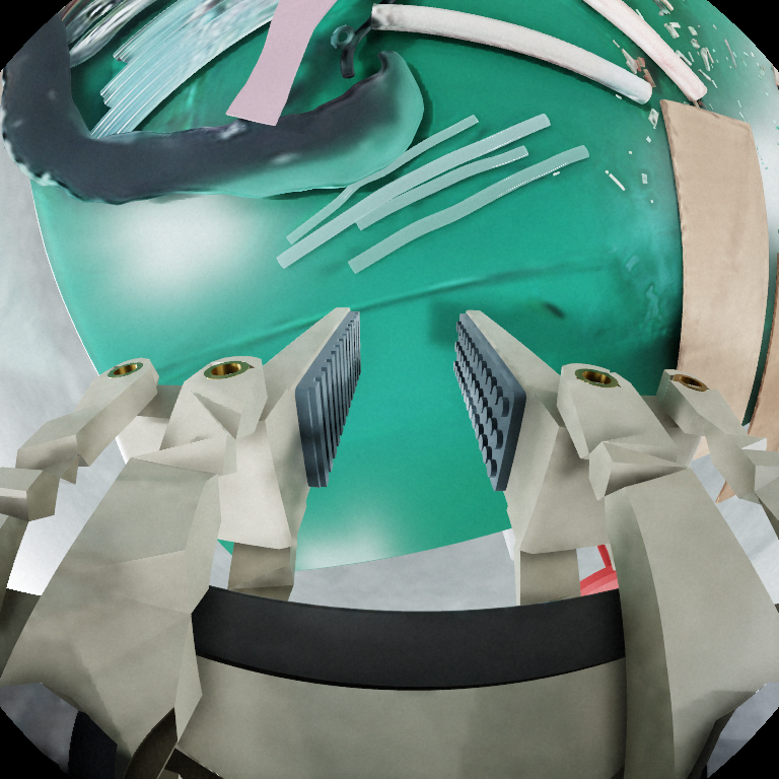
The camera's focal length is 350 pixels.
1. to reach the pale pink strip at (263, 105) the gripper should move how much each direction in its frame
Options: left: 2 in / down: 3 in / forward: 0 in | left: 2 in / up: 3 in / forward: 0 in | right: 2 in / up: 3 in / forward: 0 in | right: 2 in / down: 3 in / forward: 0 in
left: 2 in / up: 3 in / forward: 0 in
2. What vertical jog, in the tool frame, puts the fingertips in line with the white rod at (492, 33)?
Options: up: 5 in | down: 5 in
up: 5 in
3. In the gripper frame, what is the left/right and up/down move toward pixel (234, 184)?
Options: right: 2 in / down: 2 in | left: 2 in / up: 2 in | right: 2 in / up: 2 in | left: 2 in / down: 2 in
left: 2 in / up: 2 in
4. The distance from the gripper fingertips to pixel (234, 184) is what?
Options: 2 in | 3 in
3 in
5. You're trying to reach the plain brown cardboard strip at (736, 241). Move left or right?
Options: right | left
right
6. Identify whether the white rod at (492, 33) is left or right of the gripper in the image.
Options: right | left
right
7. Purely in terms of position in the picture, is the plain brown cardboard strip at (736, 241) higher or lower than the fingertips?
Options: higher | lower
higher
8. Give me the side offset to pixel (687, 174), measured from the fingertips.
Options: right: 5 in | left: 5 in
right: 5 in
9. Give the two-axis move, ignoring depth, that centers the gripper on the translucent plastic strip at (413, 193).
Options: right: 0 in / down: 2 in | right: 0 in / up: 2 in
right: 0 in / up: 2 in
